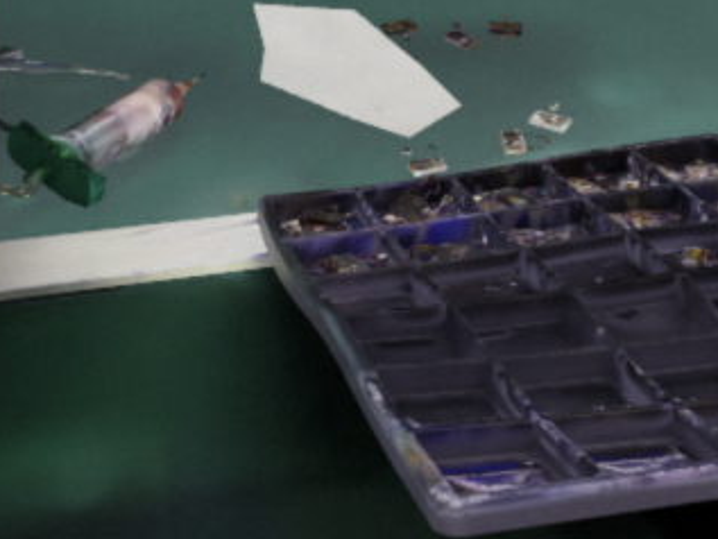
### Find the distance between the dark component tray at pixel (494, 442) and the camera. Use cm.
78.5

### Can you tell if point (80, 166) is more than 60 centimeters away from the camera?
Yes

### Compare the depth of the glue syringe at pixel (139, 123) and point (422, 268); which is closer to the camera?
point (422, 268)

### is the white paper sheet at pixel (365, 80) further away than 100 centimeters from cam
Yes

